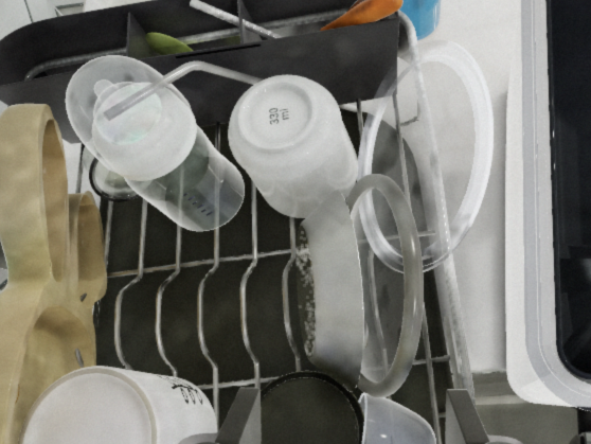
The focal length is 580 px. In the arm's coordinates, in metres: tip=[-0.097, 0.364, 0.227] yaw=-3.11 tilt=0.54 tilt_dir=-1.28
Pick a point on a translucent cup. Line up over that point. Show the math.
Translucent cup: at (400, 443)
Where the gripper would land: (394, 418)
Error right in the image ≈ 0.004 m
Error up in the image ≈ -0.014 m
Image right, in the arm's axes = (cos(yaw), sin(yaw)) = (cos(-3.11), sin(-3.11)) = (-1.000, -0.032)
Image up, in the arm's axes = (-sin(yaw), cos(yaw)) = (0.032, -1.000)
Move = error right × image right + error up × image up = 0.004 × (-1.000, -0.032) + (-0.014) × (0.032, -1.000) = (-0.004, 0.014) m
Goal = tip + move = (-0.097, 0.364) + (-0.004, 0.014) = (-0.101, 0.378) m
Distance to move = √((-0.004)² + 0.014²) = 0.015 m
Lined up already (within 0.02 m)? 0.015 < 0.02, so yes
